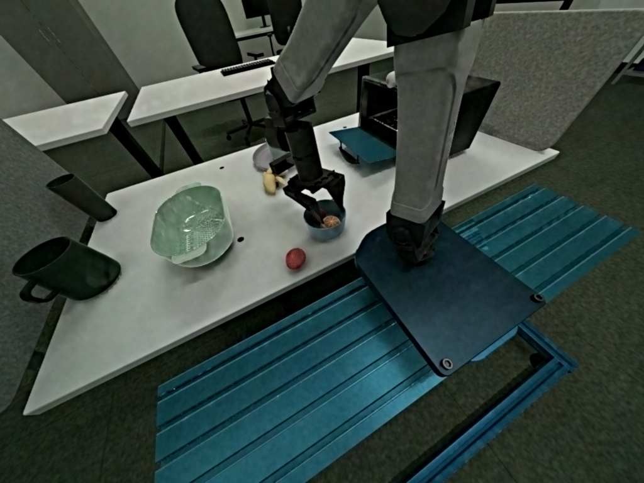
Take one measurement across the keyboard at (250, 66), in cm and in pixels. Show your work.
Physical span ≈ 36.1 cm
Edges: (220, 73), (273, 61)
Span in the image = √((273 - 220)² + (73 - 61)²) = 54 px
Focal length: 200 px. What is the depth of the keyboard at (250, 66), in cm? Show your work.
Distance from the camera = focal length × physical span / span in the image = 200 × 36.1 / 54 = 133.7 cm
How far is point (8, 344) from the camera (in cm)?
39.6
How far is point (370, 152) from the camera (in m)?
0.678
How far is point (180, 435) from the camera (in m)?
0.316
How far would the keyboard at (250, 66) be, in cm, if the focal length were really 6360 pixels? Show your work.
Distance from the camera = focal length × physical span / span in the image = 6360 × 36.1 / 54 = 4251.8 cm
